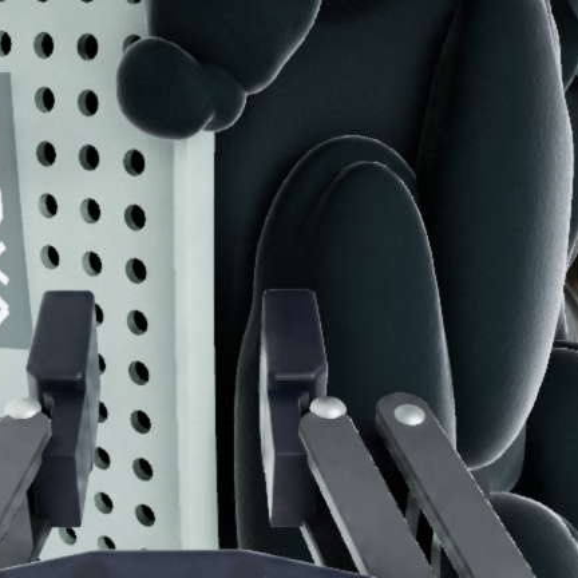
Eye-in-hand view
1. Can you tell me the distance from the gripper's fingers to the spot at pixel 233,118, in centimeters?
It measures 3.9 centimeters.
